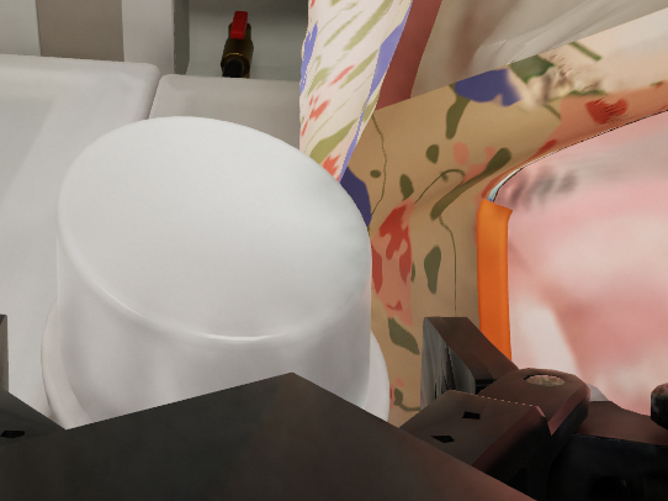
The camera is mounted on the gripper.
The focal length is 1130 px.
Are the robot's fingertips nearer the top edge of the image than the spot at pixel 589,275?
no
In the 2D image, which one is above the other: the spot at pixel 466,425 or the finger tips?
the finger tips
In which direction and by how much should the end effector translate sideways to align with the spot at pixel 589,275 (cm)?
8 centimeters to the right
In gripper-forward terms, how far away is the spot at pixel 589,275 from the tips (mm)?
45 millimeters
